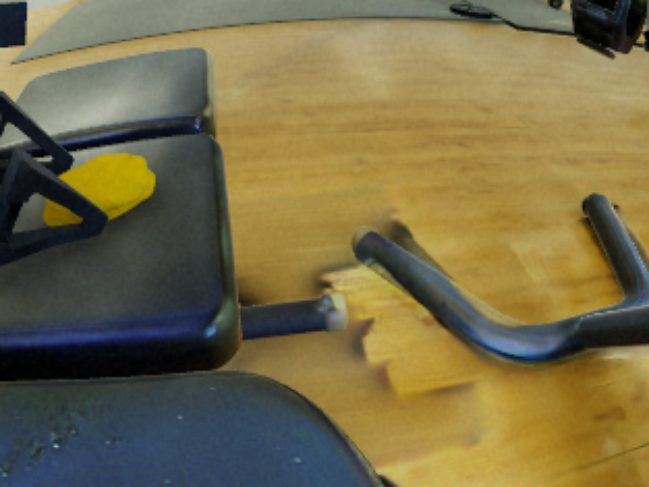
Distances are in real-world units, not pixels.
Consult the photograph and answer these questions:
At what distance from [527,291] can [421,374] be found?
1.045 ft

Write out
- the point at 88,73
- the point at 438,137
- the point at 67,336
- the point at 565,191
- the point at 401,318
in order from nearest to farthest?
the point at 67,336
the point at 88,73
the point at 401,318
the point at 565,191
the point at 438,137

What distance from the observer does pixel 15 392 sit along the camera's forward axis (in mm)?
208

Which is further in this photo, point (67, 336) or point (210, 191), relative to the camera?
point (210, 191)

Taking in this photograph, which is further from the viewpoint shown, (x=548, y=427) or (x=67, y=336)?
(x=548, y=427)

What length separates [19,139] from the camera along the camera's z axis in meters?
0.398

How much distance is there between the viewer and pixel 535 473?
0.630 m

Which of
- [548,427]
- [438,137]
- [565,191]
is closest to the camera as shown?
[548,427]

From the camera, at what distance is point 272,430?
205 millimetres

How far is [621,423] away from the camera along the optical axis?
2.270ft

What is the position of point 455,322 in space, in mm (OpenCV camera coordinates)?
(225, 131, 821)

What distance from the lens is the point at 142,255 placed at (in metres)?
0.282

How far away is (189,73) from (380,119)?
1106mm

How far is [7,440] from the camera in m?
0.184

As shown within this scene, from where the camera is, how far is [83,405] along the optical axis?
20.8cm

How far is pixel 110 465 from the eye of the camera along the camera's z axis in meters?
0.184

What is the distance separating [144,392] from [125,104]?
31.8cm

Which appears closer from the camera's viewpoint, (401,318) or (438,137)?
(401,318)

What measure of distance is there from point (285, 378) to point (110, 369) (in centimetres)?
52.8

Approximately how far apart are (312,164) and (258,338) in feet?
2.012

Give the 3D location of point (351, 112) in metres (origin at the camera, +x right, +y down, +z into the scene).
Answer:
(0.093, -0.419, 1.561)

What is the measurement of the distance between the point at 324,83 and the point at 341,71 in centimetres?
16.6

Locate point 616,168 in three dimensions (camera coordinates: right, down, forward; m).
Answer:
(0.932, -0.240, 1.379)
